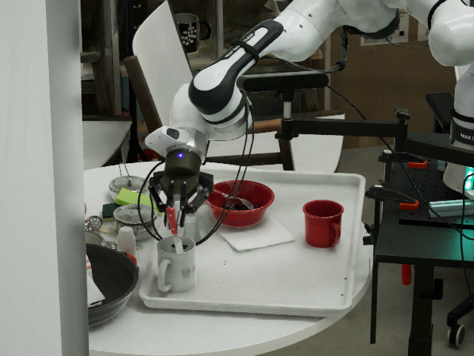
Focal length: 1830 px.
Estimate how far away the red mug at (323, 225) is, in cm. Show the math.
Real span ≈ 11.5 cm
Edges: (323, 199), (323, 248)
Span in pixels = 248 − 199 = 49 px
Depth = focal length × real span / span in pixels = 1830 × 11.5 / 49 = 429.5 cm
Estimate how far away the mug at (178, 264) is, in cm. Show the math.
Real span ≈ 7.9 cm
Edges: (157, 265), (195, 264)
Span in pixels = √((195 − 157)² + (265 − 264)²) = 38 px
Depth = focal length × real span / span in pixels = 1830 × 7.9 / 38 = 380.4 cm
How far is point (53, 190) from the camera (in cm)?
188.4
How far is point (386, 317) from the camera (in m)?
5.236
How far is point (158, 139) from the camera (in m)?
3.849
